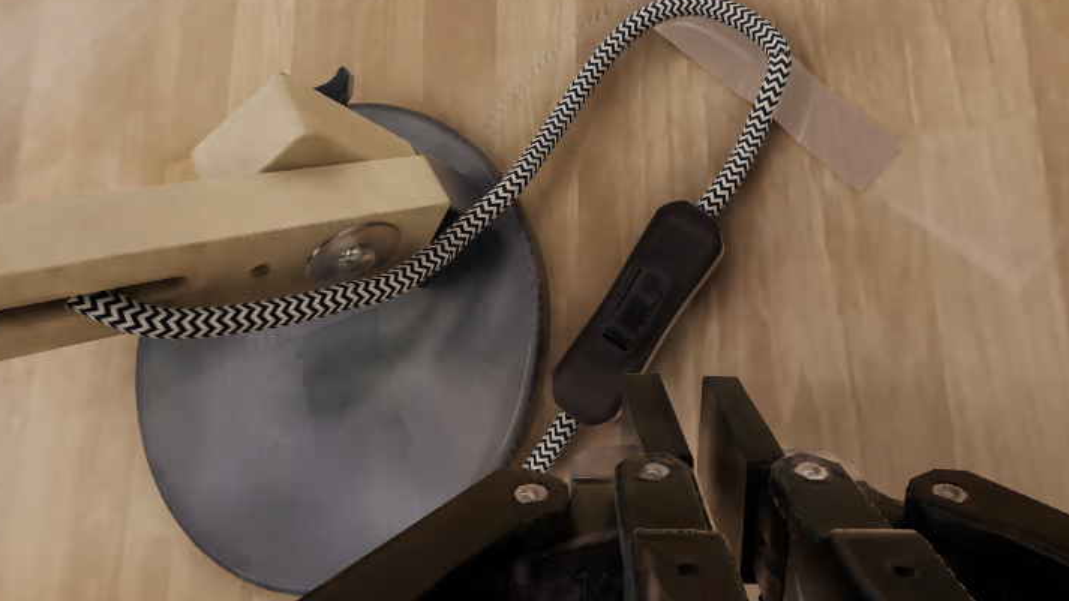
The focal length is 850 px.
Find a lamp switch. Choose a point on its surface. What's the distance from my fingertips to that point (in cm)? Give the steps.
Where the fingertips would meet: at (677, 420), depth ≈ 17.0 cm
Lamp switch: at (598, 354), depth ≈ 21.3 cm
Forward = object depth - fingertip depth = 21.3 - 17.0 = 4.3 cm
Right of the fingertips ≈ -1.5 cm
Down from the fingertips ≈ -0.6 cm
Straight-line distance = √(forward² + right² + down²) = √(4.3² + (-1.5)² + (-0.6)²) = 4.6 cm
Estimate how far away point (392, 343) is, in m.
0.245
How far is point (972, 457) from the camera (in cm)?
19.3
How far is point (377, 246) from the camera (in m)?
0.190
